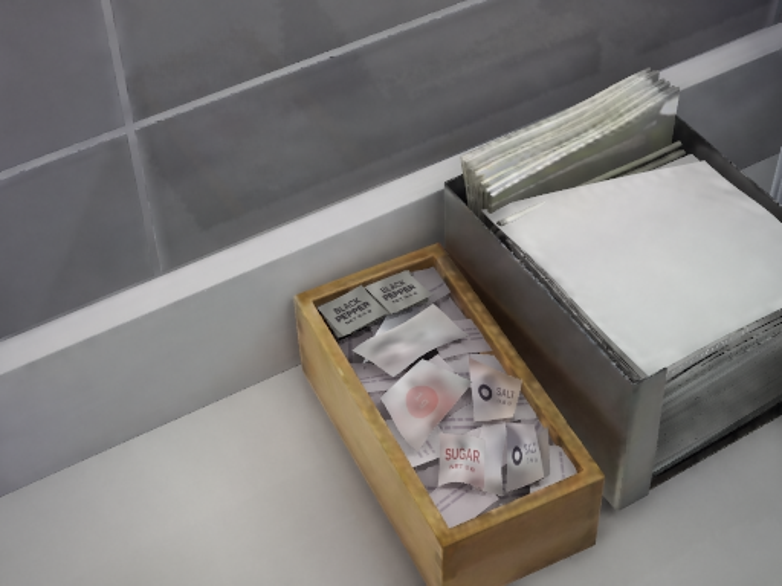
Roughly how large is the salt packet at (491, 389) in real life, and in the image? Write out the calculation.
Physical span ≈ 2.5 cm
Edge pixels: (472, 389), (520, 389)
Span in pixels = 520 - 472 = 48 px
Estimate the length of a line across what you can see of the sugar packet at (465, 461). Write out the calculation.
Physical span ≈ 2.1 cm
Edge pixels: (439, 460), (483, 462)
Span in pixels = √((483 - 439)² + (462 - 460)²) = 44 px
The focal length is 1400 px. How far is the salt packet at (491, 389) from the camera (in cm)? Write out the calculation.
Depth = focal length · physical span / span in pixels = 1400 · 2.5 / 48 = 72.9 cm
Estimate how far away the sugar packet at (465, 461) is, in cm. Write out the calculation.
Depth = focal length · physical span / span in pixels = 1400 · 2.1 / 44 = 66.8 cm
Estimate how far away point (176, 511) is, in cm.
74.5
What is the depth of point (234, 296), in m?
0.737
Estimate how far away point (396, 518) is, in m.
0.721
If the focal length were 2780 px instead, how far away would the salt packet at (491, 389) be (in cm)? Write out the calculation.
Depth = focal length · physical span / span in pixels = 2780 · 2.5 / 48 = 144.8 cm
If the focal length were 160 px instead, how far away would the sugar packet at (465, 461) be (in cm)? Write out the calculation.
Depth = focal length · physical span / span in pixels = 160 · 2.1 / 44 = 7.6 cm
